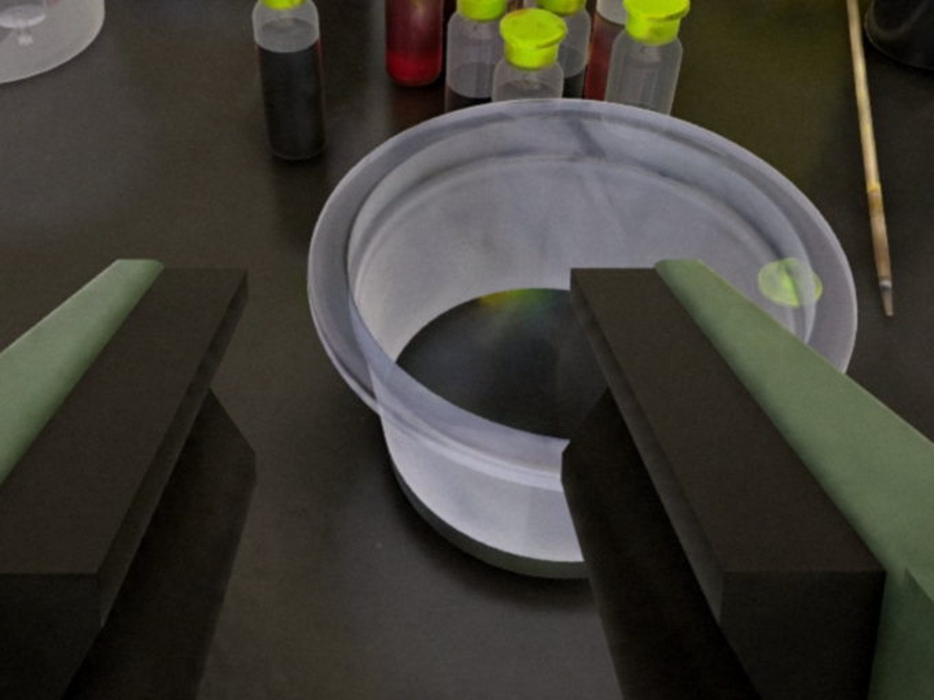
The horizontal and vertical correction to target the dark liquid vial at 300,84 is 3.0 cm left and 0.1 cm up.
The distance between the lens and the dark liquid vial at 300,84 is 30.3 cm.
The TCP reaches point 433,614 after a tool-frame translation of 0.5 cm right, 9.1 cm down and 9.7 cm forward.
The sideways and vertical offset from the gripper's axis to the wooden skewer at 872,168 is 13.5 cm right and 2.4 cm down.
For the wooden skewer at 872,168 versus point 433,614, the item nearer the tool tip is point 433,614.
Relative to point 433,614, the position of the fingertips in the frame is higher.
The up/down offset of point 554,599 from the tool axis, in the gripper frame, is 9.0 cm down.
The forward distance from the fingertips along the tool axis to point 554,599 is 10.0 cm.
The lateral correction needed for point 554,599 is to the right.
